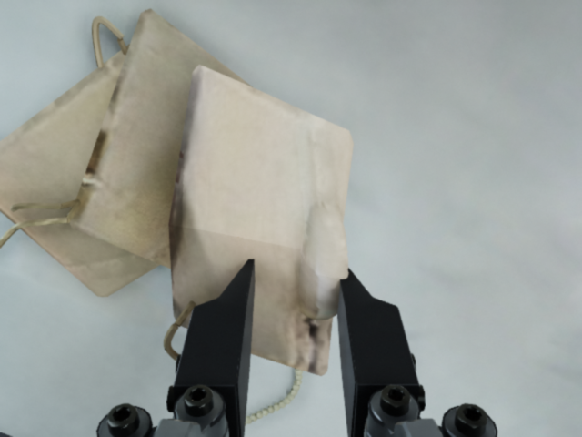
Need the farther of the surface at (316, 341) and the surface at (223, 380) from the camera.
Answer: the surface at (316, 341)
Quick one: depth of the beige pouch at (278, 171)? Answer in m. Round it.
Answer: 0.16 m
Where along the depth axis is the surface at (134, 109), counting from the camera? Answer in m. Round it.
Answer: 0.20 m
What's the camera's distance to the surface at (220, 147)? Answer in m. Round it.
Answer: 0.16 m
Find the distance between the surface at (257, 209) and the camera. Answer in m. Round it.
Answer: 0.16 m
Distance of the surface at (304, 324) relative to the beige pouch at (278, 171)? Answer in m. Round it.
Answer: 0.05 m
Estimate the real-world distance between the surface at (134, 109) and the surface at (324, 228). Answer in m. Round it.
Answer: 0.10 m
Estimate how far from the lens the surface at (324, 228) is. Answer in m. Round it.
Answer: 0.15 m
